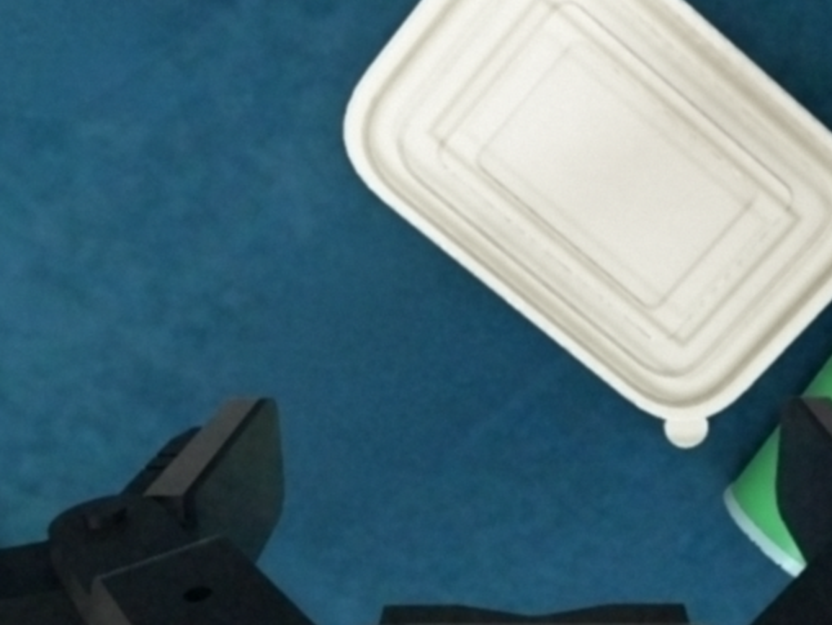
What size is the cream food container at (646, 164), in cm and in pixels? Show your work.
Actual size ≈ 18.5 cm
Edge pixels: (421, 0), (797, 336)
Size in the image = √((797 − 421)² + (336 − 0)²) = 504 px
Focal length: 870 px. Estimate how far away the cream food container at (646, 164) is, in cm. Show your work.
Depth = focal length × actual size ÷ size in the image = 870 × 18.5 ÷ 504 = 31.9 cm
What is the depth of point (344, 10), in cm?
34.9
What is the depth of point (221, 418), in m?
0.134
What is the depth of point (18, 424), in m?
0.395
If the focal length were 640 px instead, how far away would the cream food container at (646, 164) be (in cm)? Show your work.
Depth = focal length × actual size ÷ size in the image = 640 × 18.5 ÷ 504 = 23.5 cm
